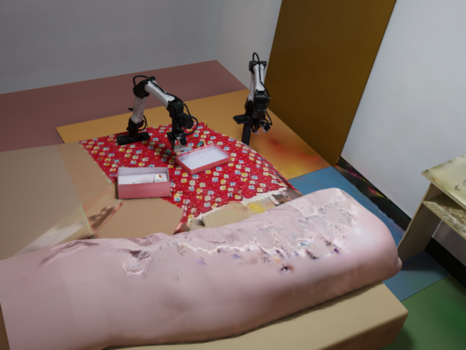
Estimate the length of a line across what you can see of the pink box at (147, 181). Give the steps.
Real size: about 28.3 cm
Edges: (117, 183), (169, 180)
Size in pixels = sqrt((169 - 117)^2 + (183 - 180)^2) = 52 px
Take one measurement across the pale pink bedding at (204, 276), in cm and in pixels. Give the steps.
Real size: about 174.2 cm
Edges: (3, 318), (393, 238)
Size in pixels = sqrt((393 - 3)^2 + (318 - 238)^2) = 398 px
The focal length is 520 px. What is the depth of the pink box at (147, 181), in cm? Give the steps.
Distance from the camera = focal length * real size / size in pixels = 520 * 28.3 / 52 = 283.0 cm
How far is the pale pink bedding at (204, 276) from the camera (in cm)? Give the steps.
Distance from the camera = focal length * real size / size in pixels = 520 * 174.2 / 398 = 227.6 cm
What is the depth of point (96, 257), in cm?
221.3
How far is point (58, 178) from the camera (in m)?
2.86
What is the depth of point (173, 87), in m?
4.66
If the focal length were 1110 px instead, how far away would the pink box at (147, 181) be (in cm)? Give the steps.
Distance from the camera = focal length * real size / size in pixels = 1110 * 28.3 / 52 = 604.1 cm
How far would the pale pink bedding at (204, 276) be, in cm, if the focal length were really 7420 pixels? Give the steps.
Distance from the camera = focal length * real size / size in pixels = 7420 * 174.2 / 398 = 3247.6 cm
